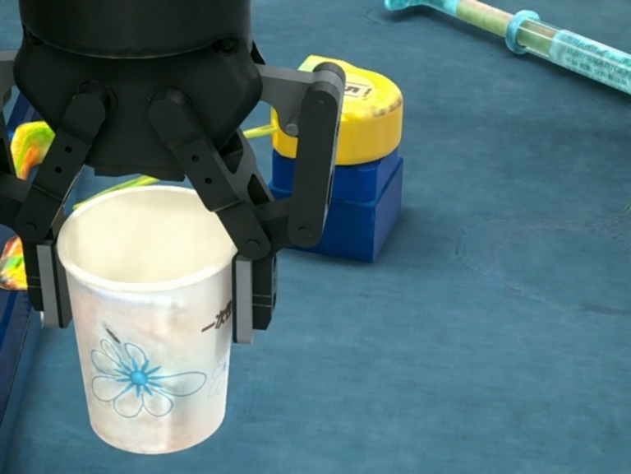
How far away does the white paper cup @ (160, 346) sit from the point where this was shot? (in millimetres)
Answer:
477mm
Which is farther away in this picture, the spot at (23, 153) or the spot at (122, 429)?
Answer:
The spot at (23, 153)
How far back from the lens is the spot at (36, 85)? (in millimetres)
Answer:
452mm
